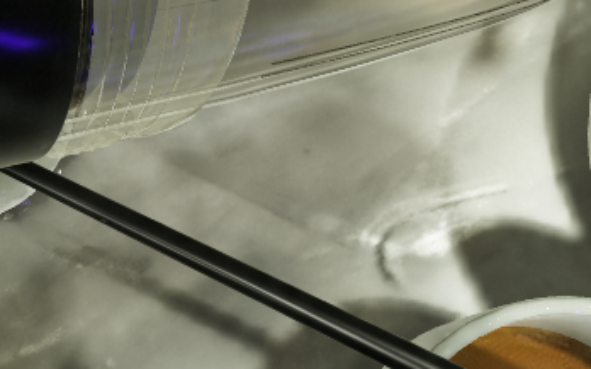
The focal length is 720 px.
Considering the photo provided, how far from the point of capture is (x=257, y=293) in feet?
0.498

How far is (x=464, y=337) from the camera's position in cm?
15.9

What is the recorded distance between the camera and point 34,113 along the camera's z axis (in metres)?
0.097

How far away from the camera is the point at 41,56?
0.291 ft

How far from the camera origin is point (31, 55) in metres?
0.088

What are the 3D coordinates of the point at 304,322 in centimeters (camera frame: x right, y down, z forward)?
(0.2, 2.8, 15.2)

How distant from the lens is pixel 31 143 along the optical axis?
0.343ft

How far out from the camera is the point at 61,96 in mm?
96

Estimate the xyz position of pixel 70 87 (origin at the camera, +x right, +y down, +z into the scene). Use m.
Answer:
(-0.031, -0.013, 0.096)

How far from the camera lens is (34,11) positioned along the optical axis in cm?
8.4

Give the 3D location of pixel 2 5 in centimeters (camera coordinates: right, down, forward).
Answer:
(-3.4, -2.1, 8.1)

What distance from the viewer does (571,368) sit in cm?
19.5

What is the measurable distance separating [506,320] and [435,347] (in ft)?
0.052
